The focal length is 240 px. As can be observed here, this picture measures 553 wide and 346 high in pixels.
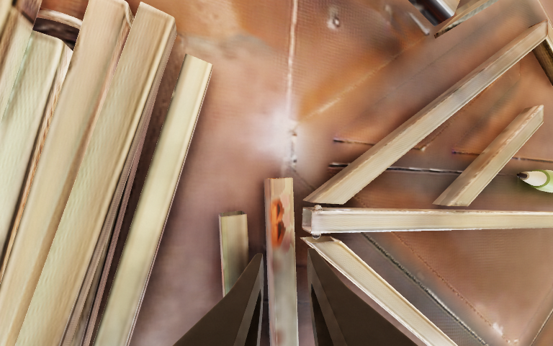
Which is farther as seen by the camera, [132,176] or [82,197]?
[132,176]

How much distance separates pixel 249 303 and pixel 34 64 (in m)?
0.111

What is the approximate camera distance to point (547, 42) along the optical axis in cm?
18.9

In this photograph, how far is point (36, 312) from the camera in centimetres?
7.4

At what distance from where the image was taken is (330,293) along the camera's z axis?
6.9 cm

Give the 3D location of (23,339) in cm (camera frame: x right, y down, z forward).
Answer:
(-7.8, 5.2, 7.3)

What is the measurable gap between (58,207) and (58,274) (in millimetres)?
24

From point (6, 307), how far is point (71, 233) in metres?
0.037

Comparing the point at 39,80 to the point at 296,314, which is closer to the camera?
the point at 39,80

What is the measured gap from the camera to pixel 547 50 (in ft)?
0.632

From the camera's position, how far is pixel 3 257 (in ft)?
0.271

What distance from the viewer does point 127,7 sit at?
94 millimetres

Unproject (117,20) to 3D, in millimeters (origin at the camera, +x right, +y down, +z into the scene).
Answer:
(-62, -59, 92)

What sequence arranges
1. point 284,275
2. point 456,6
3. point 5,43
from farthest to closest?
point 456,6, point 284,275, point 5,43

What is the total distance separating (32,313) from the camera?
74 millimetres

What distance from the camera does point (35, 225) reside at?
8.3cm

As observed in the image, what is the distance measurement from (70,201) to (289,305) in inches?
3.91

